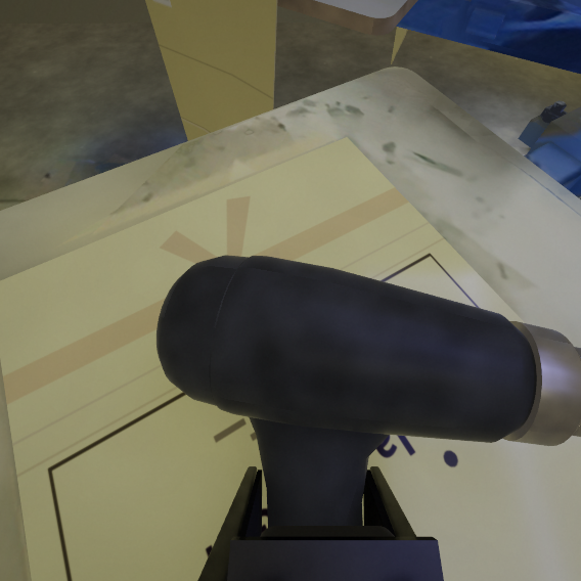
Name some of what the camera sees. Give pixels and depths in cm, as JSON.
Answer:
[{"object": "hot air blower", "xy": [319, 434], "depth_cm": 11.7}]

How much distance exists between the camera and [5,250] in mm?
262

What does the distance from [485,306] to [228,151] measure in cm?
25.7

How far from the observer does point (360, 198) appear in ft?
0.836

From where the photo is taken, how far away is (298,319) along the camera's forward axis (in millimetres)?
104

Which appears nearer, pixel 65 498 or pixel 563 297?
pixel 65 498

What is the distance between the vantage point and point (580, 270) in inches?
9.17

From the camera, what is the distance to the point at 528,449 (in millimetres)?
172

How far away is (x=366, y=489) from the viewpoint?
0.440ft

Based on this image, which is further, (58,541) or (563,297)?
(563,297)

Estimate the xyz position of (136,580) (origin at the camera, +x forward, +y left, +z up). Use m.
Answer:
(0.157, 0.072, -0.136)

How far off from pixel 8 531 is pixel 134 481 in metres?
0.072

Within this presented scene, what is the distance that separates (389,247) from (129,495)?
0.219 metres

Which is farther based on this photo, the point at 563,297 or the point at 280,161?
the point at 280,161

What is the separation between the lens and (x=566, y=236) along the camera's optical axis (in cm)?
24.7

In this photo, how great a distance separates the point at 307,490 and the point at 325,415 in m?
0.034

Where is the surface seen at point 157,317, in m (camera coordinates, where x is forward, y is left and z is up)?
(0.216, 0.088, -0.018)

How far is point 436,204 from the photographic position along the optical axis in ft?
0.875
